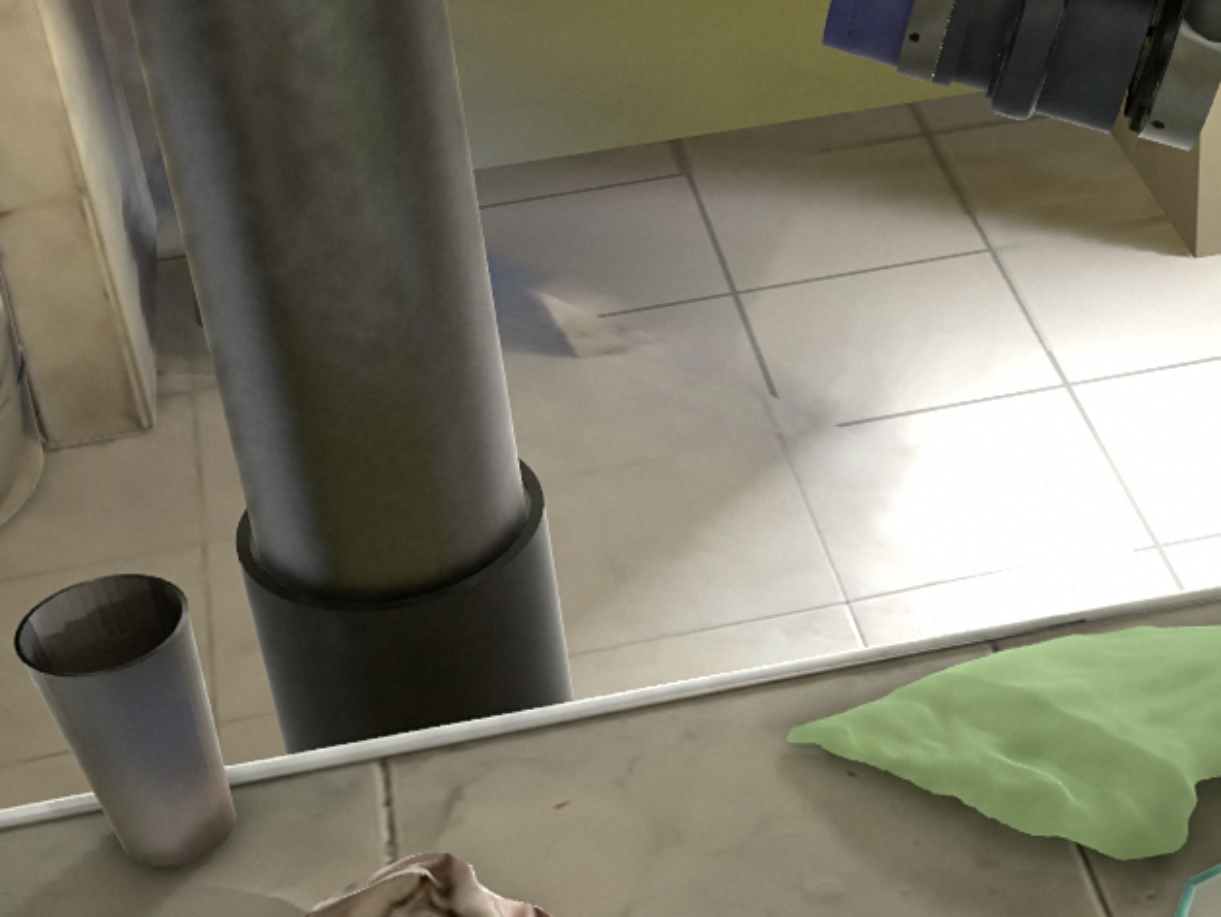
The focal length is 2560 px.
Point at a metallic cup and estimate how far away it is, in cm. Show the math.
Location: (128, 679)
Endpoints: (78, 583), (220, 843)
Span in the image = sqrt((220 - 78)^2 + (843 - 583)^2) = 296 px
True span ≈ 11.6 cm
Depth = focal length * true span / span in the image = 2560 * 11.6 / 296 = 100.3 cm
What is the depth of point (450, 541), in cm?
125.4
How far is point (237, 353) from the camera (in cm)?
119.0
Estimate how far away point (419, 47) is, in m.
1.118
